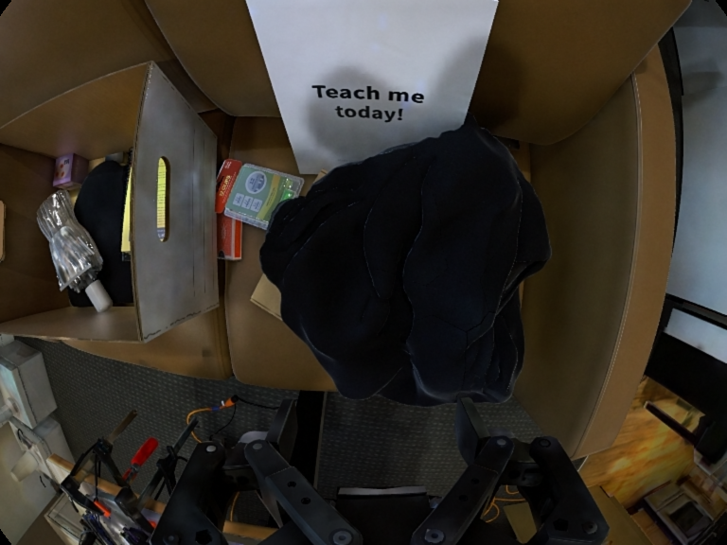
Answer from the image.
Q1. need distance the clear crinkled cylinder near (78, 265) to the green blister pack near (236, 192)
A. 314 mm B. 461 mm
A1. A

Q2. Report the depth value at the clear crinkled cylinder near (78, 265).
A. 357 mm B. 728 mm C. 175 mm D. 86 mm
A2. A

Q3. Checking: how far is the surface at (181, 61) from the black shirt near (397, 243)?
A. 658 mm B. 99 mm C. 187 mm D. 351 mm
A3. D

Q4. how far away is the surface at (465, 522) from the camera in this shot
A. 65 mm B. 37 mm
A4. A

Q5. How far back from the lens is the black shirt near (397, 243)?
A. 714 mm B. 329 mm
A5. B

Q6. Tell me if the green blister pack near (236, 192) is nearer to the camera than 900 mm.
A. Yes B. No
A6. A

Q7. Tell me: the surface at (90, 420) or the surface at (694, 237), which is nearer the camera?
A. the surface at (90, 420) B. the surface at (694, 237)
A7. B

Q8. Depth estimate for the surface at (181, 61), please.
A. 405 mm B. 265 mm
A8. B

